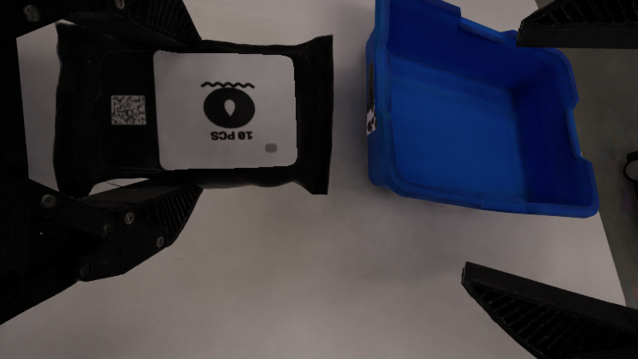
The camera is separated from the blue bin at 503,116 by 51.3 centimetres.
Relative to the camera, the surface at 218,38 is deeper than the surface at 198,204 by 4.8 centimetres.
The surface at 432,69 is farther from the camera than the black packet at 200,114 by 31.9 centimetres.
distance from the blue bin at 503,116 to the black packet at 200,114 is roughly 49.1 centimetres
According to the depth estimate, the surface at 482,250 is 43.5 centimetres from the camera.
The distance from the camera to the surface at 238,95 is 16.0 centimetres.
